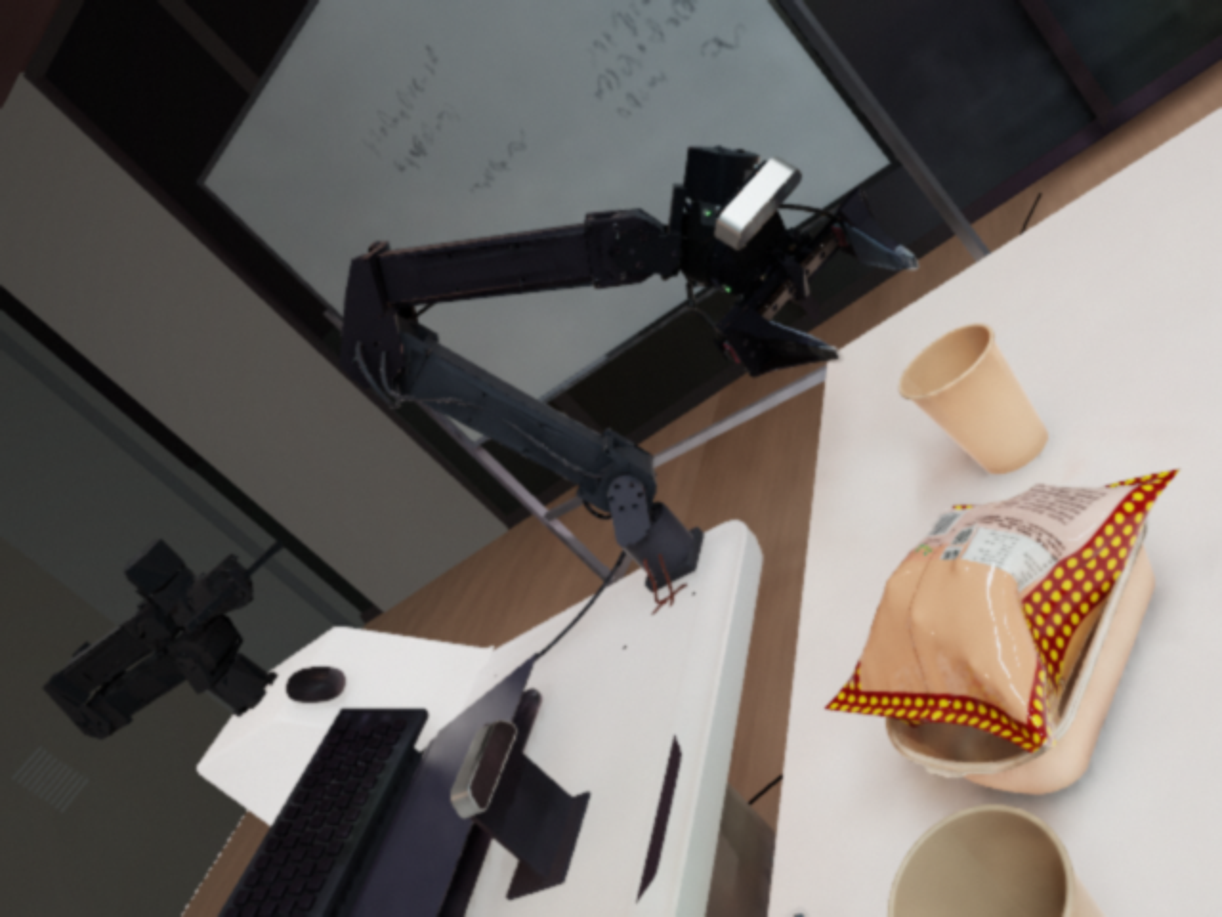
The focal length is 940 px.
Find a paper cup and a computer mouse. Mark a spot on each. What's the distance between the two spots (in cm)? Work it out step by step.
Paper cup: pixel (986, 411), depth ≈ 65.8 cm
Computer mouse: pixel (312, 679), depth ≈ 111.2 cm
Gap in the image plane ≈ 68.6 cm
Depth gap = 111.2 - 65.8 = 45.4 cm
Total distance = √(gap in the image plane² + depth gap²) = √(68.6² + 45.4²) = 82.3 cm
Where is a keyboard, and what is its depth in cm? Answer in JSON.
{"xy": [308, 864], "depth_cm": 91.3}
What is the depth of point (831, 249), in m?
0.77
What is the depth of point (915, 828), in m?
0.52
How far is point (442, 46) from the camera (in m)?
1.91
